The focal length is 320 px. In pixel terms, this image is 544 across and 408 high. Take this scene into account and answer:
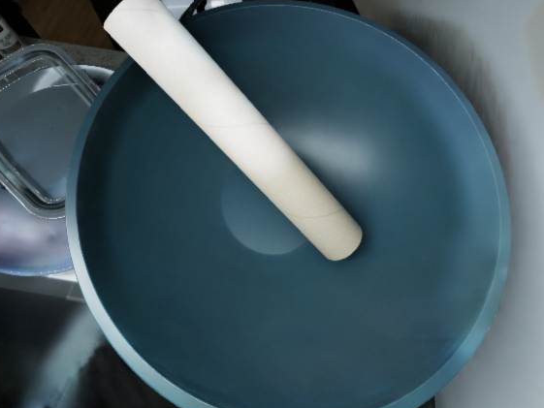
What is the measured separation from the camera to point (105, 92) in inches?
8.27

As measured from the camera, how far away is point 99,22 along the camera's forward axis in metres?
1.63

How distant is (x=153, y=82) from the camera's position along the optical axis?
0.815ft

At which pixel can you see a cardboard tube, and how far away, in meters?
(164, 35), 0.187 meters

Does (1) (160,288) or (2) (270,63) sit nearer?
(1) (160,288)

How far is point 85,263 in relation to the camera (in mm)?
188

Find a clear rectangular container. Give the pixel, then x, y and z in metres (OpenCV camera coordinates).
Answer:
[27,101], at (-0.270, -0.114, 0.314)

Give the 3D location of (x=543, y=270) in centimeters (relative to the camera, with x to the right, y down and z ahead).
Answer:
(19.0, 4.1, 25.5)

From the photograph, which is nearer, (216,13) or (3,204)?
(216,13)

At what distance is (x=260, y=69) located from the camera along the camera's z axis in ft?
0.99

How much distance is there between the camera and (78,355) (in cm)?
29.4

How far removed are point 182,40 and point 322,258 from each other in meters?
0.23

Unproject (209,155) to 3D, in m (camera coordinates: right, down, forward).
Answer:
(-0.067, -0.055, 0.325)

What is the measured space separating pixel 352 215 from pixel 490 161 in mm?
129

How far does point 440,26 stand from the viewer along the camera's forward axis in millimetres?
401

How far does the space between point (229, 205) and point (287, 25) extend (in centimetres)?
18.5

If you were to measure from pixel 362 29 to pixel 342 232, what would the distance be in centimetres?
17.5

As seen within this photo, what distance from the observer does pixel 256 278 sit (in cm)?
31.0
